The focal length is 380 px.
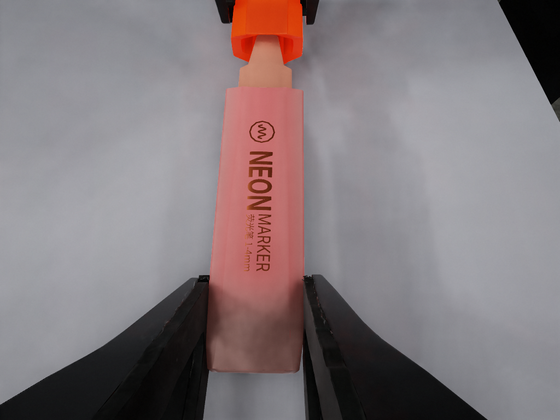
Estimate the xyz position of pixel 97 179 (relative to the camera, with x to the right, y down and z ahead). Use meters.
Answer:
(-0.068, -0.011, 0.142)

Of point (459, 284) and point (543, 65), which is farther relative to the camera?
point (543, 65)

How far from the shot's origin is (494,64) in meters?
0.164

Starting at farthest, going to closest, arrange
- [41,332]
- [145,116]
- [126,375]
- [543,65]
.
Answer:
[543,65] > [145,116] > [41,332] > [126,375]

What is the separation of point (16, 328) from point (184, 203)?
0.219ft

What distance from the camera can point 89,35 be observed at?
16.7 cm

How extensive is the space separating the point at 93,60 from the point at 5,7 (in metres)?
0.053

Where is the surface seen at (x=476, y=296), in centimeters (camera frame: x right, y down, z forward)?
(6.7, 2.9, 12.9)

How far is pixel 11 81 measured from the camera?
0.157m

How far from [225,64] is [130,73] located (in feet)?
0.130

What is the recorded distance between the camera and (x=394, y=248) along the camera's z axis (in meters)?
0.135

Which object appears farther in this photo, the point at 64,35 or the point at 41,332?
the point at 64,35

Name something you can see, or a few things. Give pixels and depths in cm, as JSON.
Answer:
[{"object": "pink highlighter", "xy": [270, 222], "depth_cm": 9.7}]

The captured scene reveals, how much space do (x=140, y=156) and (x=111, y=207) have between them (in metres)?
0.022

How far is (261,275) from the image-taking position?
92mm

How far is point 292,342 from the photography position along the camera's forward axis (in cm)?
8.8

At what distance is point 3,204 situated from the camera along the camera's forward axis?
138 millimetres

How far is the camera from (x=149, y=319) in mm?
70
